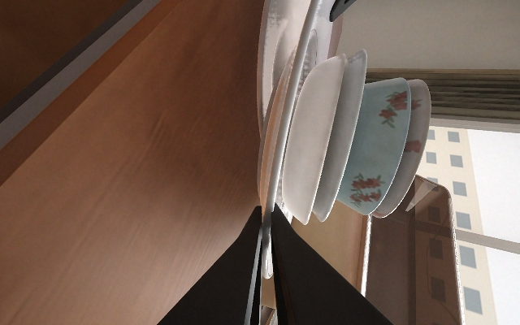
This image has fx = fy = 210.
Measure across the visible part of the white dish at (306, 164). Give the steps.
Actual size ≈ 11.6 cm
Opposite edges: (291, 214), (324, 60)
Size in the image = sqrt((324 - 291)^2 + (214 - 60)^2) = 157 px
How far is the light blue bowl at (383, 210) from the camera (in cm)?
14.3
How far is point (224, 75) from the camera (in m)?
0.165
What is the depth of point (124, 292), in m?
0.113
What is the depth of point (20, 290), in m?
0.073
